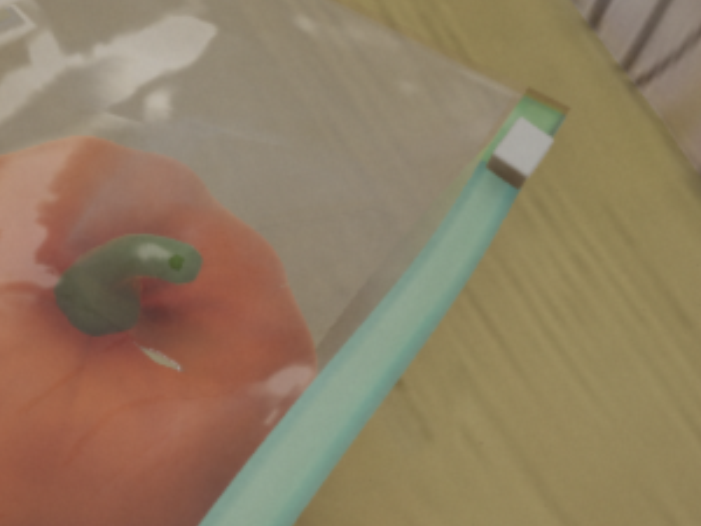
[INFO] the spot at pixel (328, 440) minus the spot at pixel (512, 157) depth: -75 millimetres.
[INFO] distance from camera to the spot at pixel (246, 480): 164 millimetres.
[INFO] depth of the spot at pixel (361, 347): 191 millimetres.
